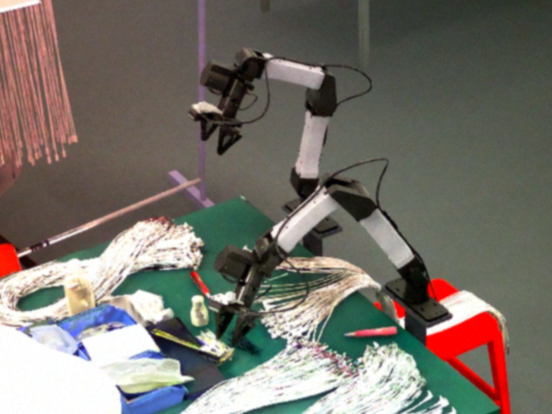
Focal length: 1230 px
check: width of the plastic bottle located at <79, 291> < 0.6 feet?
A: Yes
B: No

A

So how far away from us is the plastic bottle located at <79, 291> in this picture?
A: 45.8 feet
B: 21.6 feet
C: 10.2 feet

C

